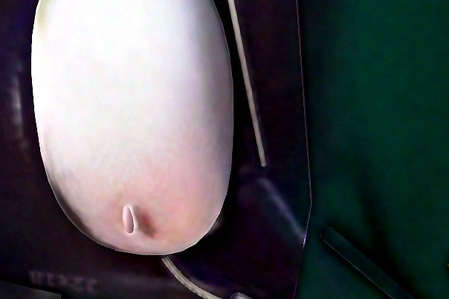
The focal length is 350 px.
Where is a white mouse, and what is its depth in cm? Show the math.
Pixel: (133, 158)
Endpoints: (34, 104), (233, 104)
Apparent span = 233 − 34 = 199 px
Real span ≈ 6.6 cm
Distance = focal length × real span ÷ apparent span = 350 × 6.6 ÷ 199 = 11.6 cm
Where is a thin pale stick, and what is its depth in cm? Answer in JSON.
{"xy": [241, 59], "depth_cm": 13.3}
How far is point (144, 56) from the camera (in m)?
0.107
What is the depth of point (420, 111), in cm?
14.4
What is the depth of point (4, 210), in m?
0.156
